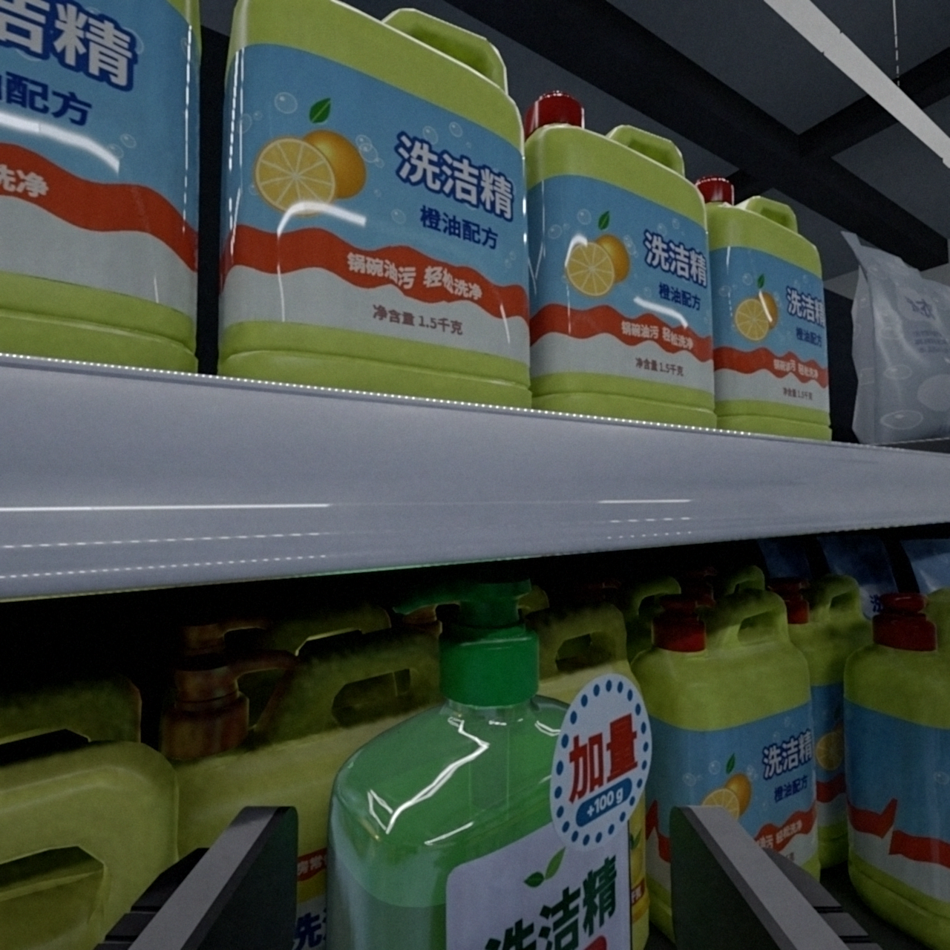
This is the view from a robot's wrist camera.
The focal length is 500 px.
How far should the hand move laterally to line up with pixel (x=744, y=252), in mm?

Right 183 millimeters

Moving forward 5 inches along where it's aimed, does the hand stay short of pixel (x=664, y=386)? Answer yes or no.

Yes

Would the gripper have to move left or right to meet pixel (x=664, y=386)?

Right

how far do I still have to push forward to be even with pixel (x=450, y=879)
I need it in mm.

About 63 millimeters

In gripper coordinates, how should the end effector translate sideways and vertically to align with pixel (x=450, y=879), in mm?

Left 8 millimeters, down 43 millimeters

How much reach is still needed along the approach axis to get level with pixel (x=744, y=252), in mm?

About 256 millimeters

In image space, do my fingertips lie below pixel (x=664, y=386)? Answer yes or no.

Yes

